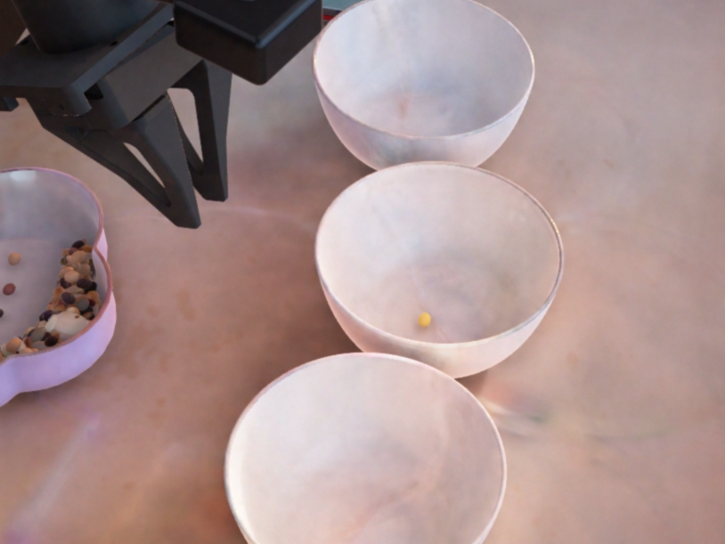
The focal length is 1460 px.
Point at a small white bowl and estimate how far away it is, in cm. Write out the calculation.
Pixel: (496, 269)
Opposite edges: (317, 229), (553, 298)
Apparent span = sqrt((553 - 317)^2 + (298 - 229)^2) = 246 px
Real span: about 11.8 cm
Distance = focal length * real span / apparent span = 1460 * 11.8 / 246 = 70.0 cm
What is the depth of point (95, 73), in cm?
56.3
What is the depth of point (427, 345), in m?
0.652
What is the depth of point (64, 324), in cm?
68.8
